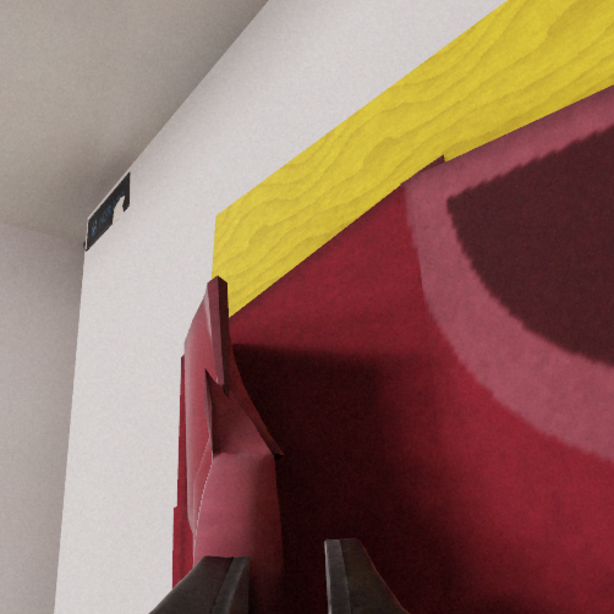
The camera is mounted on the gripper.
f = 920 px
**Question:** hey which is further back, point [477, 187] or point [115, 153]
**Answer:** point [115, 153]

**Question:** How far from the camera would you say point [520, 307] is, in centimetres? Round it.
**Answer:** approx. 16cm

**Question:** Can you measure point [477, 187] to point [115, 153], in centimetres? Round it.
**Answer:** approx. 56cm

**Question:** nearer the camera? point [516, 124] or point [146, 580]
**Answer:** point [516, 124]

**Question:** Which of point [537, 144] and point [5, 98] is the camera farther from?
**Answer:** point [5, 98]

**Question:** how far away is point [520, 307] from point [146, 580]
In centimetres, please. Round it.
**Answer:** approx. 43cm

